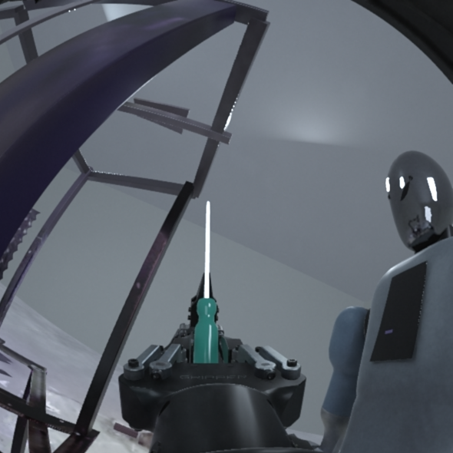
gripper approach distance pixel <349, 432> (inches) = 0.8
fingertip-to-pixel <439, 211> distance (inches) = 16.6
left/right shift for pixel <349, 432> (inches) = right by 7.8
fingertips to pixel <430, 209> along approach axis (inches) = 1.8
